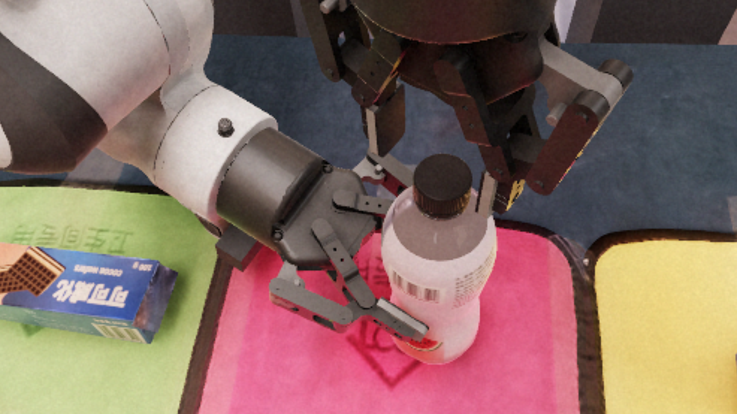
Find the distance between the spot at 310,313 and the camera. (in meters) Use a full sentence. -> Along the camera's viewing axis, the spot at 310,313 is 0.427 metres out.
Find the distance between the spot at 73,209 and the camera. (in meters) Use a full sentence. -> Along the camera's viewing axis, the spot at 73,209 is 0.600 metres out.
Find the distance between the spot at 301,224 and the camera. (in meters) Use a full sentence. -> Along the camera's viewing axis, the spot at 301,224 is 0.447 metres out.
Find the distance between the spot at 352,334 and the camera. (in meters) Use a full sentence. -> Along the camera's viewing axis, the spot at 352,334 is 0.520 metres out.
